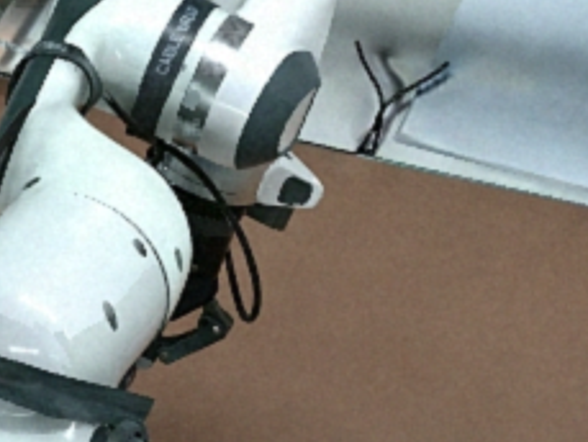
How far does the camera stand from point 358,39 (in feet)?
6.735

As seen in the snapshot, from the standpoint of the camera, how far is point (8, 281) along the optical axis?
3.152 feet

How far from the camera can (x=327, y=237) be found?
186.8 cm

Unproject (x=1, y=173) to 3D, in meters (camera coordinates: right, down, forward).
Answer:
(-0.170, -0.028, 1.093)

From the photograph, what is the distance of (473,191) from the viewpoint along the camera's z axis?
189.3 cm

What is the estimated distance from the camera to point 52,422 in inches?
37.89

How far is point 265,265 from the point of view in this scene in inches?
72.89

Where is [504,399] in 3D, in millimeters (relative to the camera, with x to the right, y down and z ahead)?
(194, 164, 1735)

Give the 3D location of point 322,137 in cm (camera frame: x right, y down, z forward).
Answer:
(2.9, -8.7, 196.8)

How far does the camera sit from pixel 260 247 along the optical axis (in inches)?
73.46

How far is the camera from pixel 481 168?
6.322 feet

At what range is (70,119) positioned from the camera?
1106 mm
